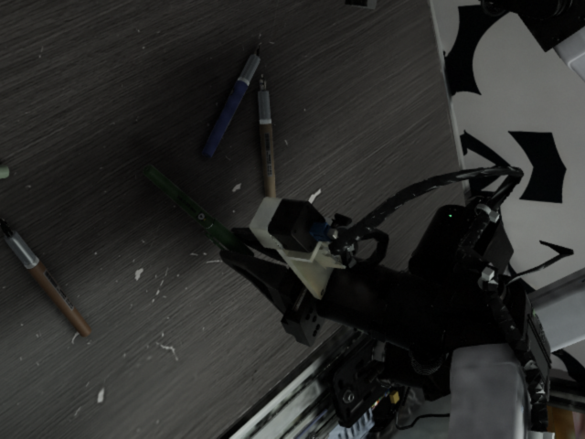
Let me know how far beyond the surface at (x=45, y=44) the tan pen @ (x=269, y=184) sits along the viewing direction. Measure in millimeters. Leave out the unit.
193
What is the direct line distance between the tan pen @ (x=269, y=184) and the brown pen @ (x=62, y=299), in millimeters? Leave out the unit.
254
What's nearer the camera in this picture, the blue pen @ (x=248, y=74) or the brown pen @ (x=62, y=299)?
brown pen
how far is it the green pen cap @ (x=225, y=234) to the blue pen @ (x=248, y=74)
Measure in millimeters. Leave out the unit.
158
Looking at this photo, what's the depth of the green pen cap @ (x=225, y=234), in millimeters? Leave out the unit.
807
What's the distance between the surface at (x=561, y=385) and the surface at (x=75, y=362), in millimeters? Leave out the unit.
790
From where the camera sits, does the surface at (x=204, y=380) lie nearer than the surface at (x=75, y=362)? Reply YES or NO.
NO.
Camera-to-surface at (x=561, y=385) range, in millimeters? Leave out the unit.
1304
